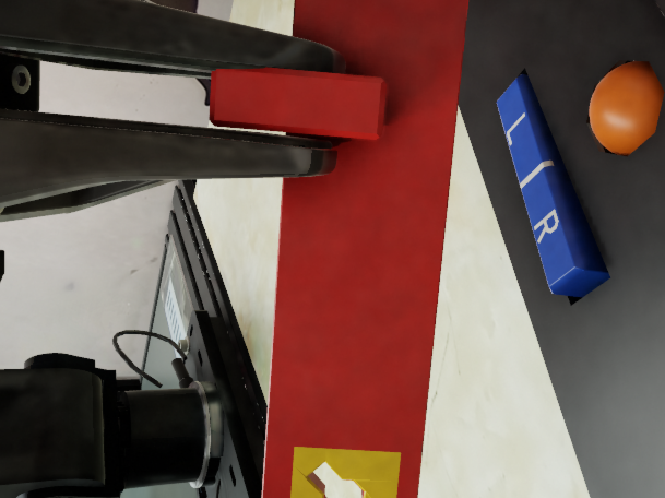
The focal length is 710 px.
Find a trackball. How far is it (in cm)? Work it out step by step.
Pixel: (629, 121)
Edges: (595, 134), (658, 79)
Size in pixels = sqrt((658 - 595)^2 + (134 - 79)^2) = 84 px
Physical size ≈ 1.8 cm
Distance from the camera = focal length * physical size / size in pixels = 710 * 1.8 / 84 = 15.2 cm
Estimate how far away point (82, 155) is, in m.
0.108
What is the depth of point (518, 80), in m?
0.188
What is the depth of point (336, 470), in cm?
14.7
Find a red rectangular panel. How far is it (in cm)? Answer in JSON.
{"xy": [382, 258], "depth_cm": 14.0}
